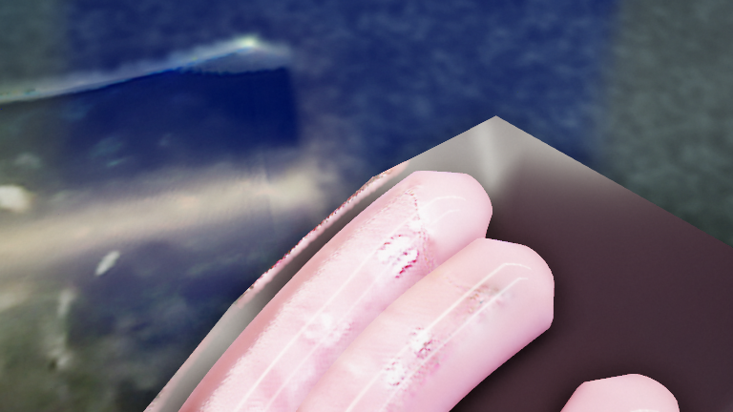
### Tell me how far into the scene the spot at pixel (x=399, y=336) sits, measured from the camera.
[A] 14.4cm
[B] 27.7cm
B

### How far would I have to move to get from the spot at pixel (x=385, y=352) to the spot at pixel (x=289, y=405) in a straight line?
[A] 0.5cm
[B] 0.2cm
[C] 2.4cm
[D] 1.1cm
C

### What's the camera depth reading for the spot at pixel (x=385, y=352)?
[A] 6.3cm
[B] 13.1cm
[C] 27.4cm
C

